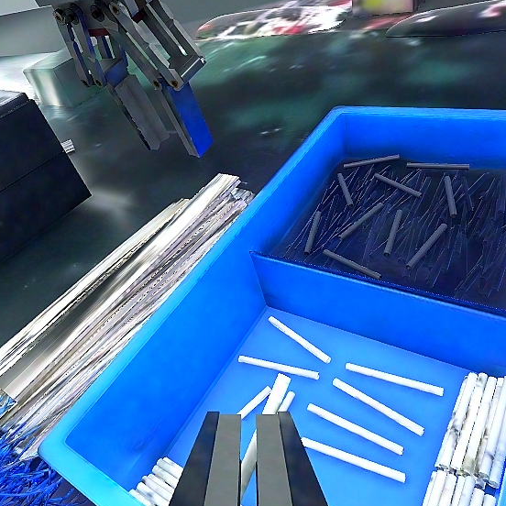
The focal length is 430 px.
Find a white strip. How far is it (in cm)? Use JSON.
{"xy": [38, 365], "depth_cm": 30.2}
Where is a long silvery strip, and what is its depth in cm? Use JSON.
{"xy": [12, 409], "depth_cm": 29.0}
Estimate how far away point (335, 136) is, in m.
0.39
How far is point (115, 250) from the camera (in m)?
0.44
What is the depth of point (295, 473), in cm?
10.8
